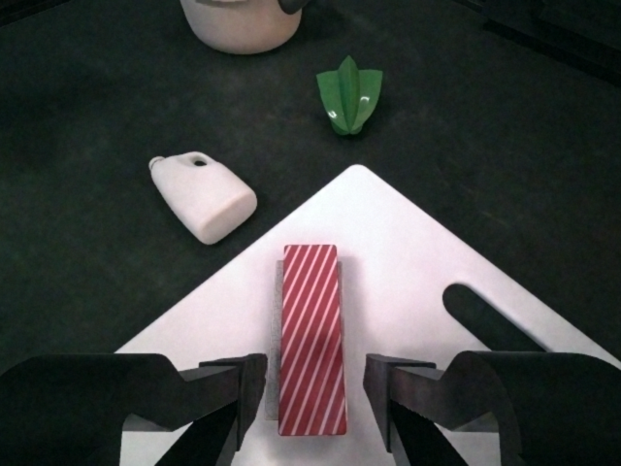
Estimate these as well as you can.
Operator: What's the camera's distance to the point at (476, 172)?
Robot: 0.207 metres
Operator: Which object, the point at (203, 404) or the point at (222, 281), has more distance to the camera?
Robot: the point at (222, 281)
Operator: How far into the scene is the white container at (198, 206), counting from the camera?
Robot: 0.161 metres
Operator: how far away is the point at (597, 1) from the camera in this shot
Robot: 0.233 metres
Operator: Of the two, the point at (493, 10) and the point at (8, 340), which is closest to the camera?
Robot: the point at (8, 340)
Operator: what depth is the point at (242, 58) at
Robot: 0.267 metres
